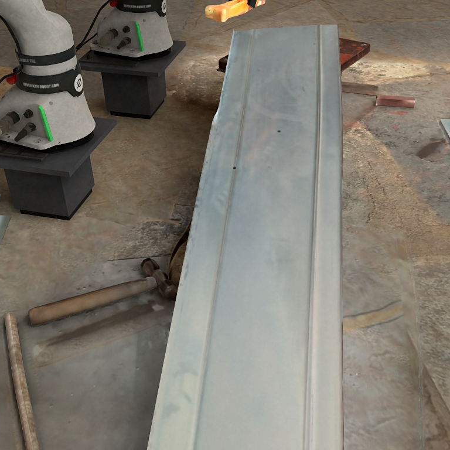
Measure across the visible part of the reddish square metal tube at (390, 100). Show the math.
Actual size ≈ 10.7 cm
Endpoints: (376, 100), (414, 102)
Size in the image = sqrt((414 - 376)^2 + (102 - 100)^2) = 38 px
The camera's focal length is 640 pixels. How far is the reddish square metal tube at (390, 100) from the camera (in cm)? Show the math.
Distance = focal length * actual size / size in the image = 640 * 10.7 / 38 = 180.2 cm
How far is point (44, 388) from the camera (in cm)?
102.5
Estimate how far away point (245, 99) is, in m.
1.294
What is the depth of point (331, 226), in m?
1.054
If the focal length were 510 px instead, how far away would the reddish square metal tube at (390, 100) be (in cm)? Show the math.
Distance = focal length * actual size / size in the image = 510 * 10.7 / 38 = 143.6 cm
